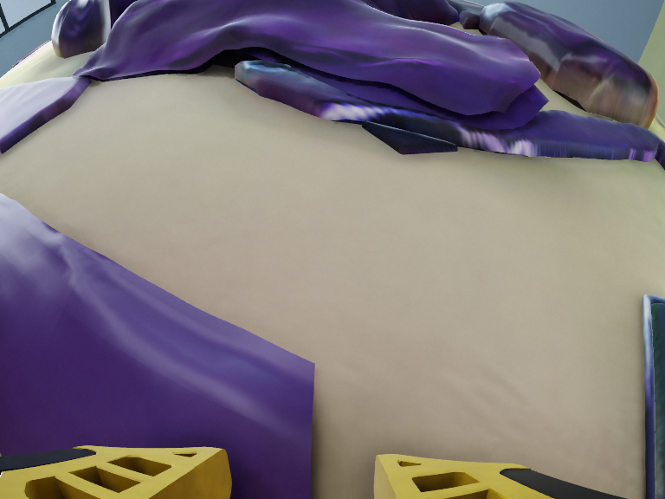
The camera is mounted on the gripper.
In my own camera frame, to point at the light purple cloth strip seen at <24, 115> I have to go up.
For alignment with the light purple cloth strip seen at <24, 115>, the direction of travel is left.
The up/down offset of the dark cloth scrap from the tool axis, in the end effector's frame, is 0.11 meters up.
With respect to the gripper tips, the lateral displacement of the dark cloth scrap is 0.04 meters right.
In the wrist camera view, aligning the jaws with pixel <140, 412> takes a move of 0.05 meters left and 0.00 meters up.
